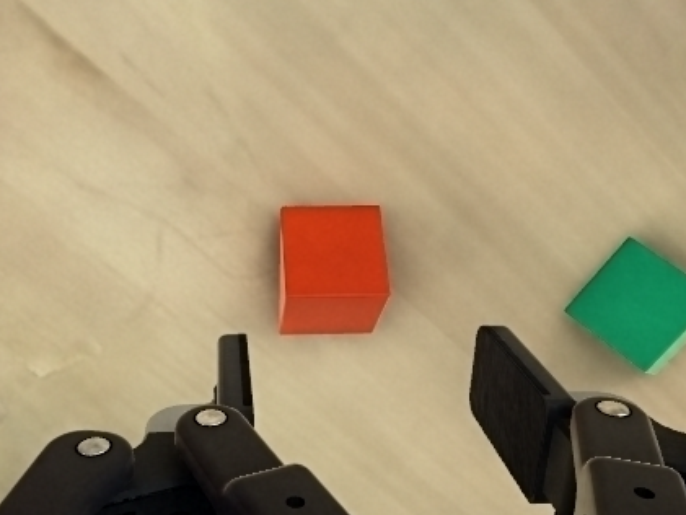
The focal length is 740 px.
Prompt: For my lab report, what is the width of the small red triangle block near (334, 263) in cm?
Response: 3.0 cm.

Prompt: Based on this photo, what's the distance between the small red triangle block near (334, 263) and the green block near (623, 300) in cm?
Response: 9.0 cm.

Prompt: How far away does the green block near (623, 300) sit from the point where this was shot in cm?
Response: 22.2 cm.

Prompt: What's the z-distance of the small red triangle block near (334, 263) from the camera in cm?
Response: 20.8 cm.

